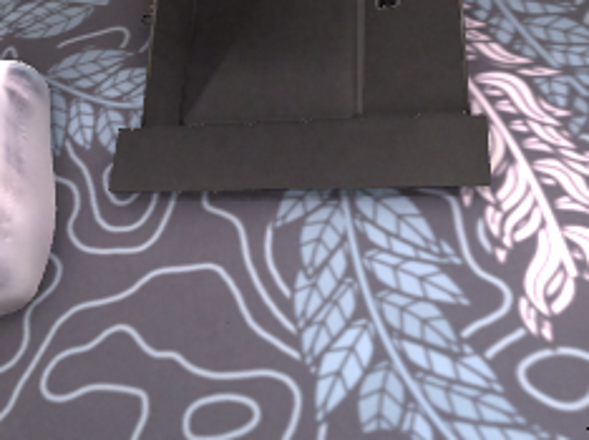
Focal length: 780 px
Input: Who's closer to the camera, the black drive bracket at (245,91) or the point at (555,431)?
Output: It's the point at (555,431).
Input: Which is farther away in this picture, the point at (54,275) or the point at (356,423)?
Output: Farther: the point at (54,275)
Input: Looking at this photo, is the point at (263,64) or the point at (177,388) farther from where the picture was taken?
Output: The point at (263,64), it's more distant.
Input: How far off is the white mouse at (6,189) from the point at (177,388)?
Output: I'd say 0.095 m.
Input: How much distance lies between the black drive bracket at (245,91) and the point at (54,275), point to point?
Output: Looks like 0.104 m.
